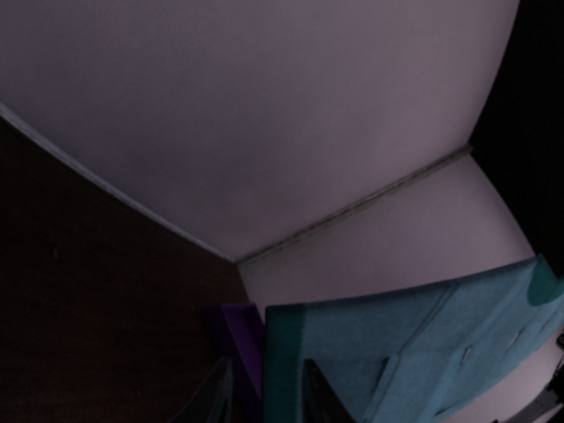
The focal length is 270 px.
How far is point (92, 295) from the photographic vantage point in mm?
246

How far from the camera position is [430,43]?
1.241 feet

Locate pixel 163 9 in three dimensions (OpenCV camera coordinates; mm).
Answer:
(-129, -220, 216)

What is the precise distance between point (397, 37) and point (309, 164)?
321 mm

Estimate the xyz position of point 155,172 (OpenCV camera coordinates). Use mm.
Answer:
(-216, -67, 422)

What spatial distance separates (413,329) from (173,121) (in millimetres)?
380

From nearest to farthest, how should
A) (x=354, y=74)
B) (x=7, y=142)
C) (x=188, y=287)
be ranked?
(x=7, y=142)
(x=354, y=74)
(x=188, y=287)

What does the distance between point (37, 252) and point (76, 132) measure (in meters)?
0.184

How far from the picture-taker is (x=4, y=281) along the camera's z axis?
139 mm

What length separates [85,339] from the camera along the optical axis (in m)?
0.204

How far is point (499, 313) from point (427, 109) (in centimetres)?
58.4

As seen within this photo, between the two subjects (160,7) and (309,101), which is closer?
(160,7)

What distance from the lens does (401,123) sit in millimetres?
571

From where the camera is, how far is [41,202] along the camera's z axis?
219 millimetres

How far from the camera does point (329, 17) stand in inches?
11.61

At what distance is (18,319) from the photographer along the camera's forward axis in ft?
0.454

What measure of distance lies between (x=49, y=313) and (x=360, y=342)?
0.270 meters

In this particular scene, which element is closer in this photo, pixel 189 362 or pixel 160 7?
pixel 160 7

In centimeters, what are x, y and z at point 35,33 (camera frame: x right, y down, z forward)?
(-26.7, -19.2, 15.5)

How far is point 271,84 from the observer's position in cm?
36.7

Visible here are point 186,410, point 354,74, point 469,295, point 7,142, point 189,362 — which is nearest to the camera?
point 186,410

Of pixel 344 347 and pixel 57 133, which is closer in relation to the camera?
pixel 344 347

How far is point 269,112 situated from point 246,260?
571mm
